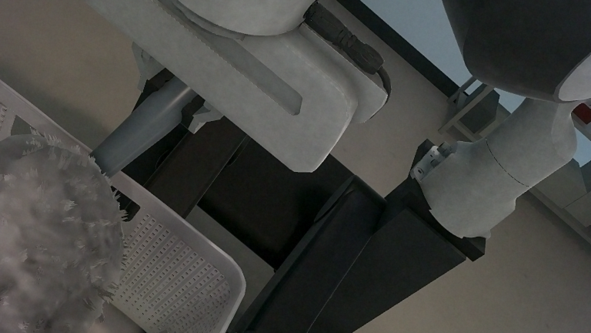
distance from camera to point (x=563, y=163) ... 743 millimeters
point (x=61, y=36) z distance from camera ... 1627 millimeters
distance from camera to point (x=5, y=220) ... 223 millimeters
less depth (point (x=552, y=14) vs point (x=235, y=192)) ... Point (x=552, y=14)
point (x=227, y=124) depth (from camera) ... 906 millimeters
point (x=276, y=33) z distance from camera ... 236 millimeters
